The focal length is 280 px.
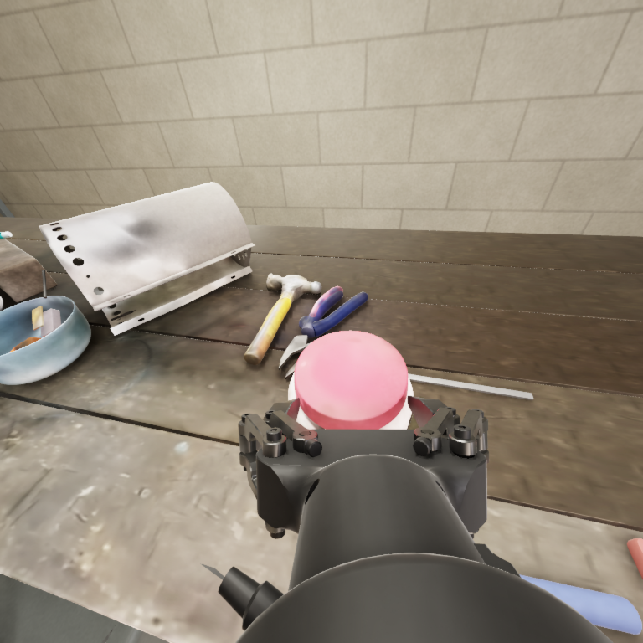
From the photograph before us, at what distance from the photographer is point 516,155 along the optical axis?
112.1 centimetres

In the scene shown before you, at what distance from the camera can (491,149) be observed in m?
1.127

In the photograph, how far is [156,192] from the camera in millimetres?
1589

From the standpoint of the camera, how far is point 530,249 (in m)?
0.602

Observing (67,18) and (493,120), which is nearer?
(493,120)

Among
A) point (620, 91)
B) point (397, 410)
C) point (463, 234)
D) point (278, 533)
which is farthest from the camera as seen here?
point (620, 91)

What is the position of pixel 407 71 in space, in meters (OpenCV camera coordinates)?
(0.321, -0.934, 1.031)

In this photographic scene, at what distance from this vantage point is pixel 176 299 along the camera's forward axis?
533mm

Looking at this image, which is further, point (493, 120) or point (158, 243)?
point (493, 120)

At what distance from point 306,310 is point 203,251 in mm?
203

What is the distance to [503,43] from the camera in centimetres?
93.5

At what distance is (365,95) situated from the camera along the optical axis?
3.614 ft

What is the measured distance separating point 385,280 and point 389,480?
50.2 centimetres

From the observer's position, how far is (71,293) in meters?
0.587

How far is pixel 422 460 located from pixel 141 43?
178.4 centimetres

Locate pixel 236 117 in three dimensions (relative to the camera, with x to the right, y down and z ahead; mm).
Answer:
(-386, -926, 1252)

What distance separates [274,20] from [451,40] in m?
0.644
